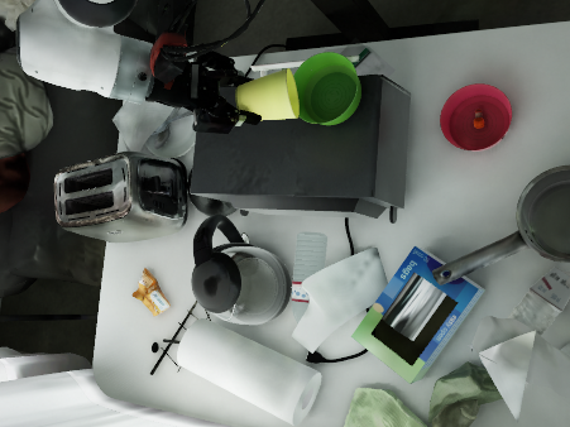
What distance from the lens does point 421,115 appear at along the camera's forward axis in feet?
3.86

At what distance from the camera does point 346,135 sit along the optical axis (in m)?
1.02

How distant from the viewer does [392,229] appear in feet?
3.85

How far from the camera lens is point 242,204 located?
111.9 centimetres

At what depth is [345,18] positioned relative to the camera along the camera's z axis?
1740 mm

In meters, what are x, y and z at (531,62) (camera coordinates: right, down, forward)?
(0.433, -0.266, 1.104)

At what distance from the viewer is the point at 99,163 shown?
1278mm

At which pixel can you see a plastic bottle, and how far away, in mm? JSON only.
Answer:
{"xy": [312, 250], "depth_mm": 1176}

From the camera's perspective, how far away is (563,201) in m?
1.05

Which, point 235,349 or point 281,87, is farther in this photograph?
point 235,349

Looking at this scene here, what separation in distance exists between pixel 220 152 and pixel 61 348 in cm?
170.8

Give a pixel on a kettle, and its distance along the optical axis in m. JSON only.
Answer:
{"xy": [240, 297], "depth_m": 1.102}

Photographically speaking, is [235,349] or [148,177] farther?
[148,177]

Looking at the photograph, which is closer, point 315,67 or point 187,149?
point 315,67

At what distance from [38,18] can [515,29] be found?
810 mm

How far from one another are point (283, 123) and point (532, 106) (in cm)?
43.5

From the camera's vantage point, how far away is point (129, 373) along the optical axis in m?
1.40

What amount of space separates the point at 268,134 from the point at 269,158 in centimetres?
4.4

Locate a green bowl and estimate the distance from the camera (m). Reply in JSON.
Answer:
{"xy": [320, 81], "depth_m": 1.049}

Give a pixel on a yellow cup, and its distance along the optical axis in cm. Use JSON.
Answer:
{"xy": [273, 99], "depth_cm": 90.5}

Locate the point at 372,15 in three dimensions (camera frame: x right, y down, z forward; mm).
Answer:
(248, -565, 1772)
